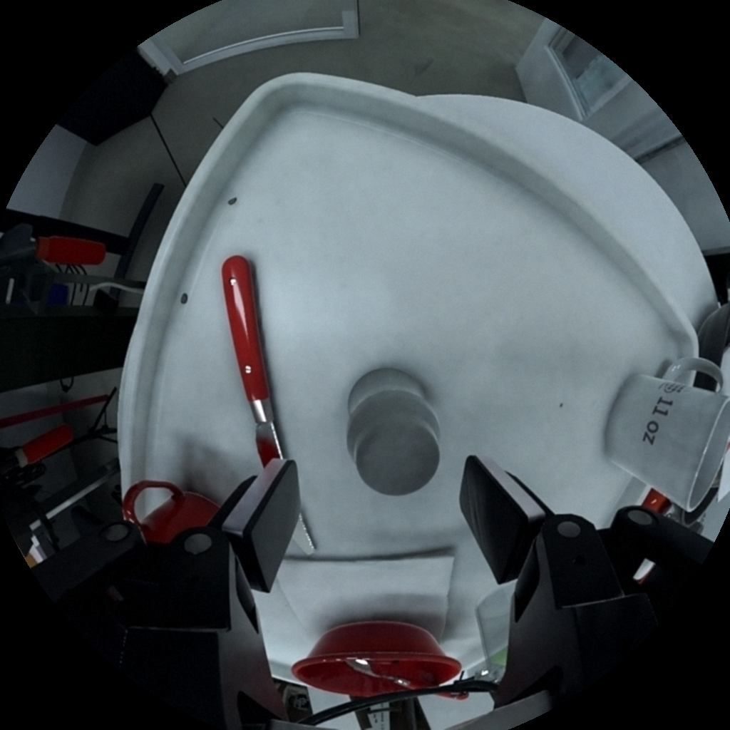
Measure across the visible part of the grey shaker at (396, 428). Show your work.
True span ≈ 3.6 cm
Opposite edges: (348, 454), (433, 410)
Span in the image = √((433 − 348)² + (454 − 410)²) = 96 px
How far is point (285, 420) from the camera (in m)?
0.155
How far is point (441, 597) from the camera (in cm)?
16.9
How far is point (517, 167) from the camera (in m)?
0.115
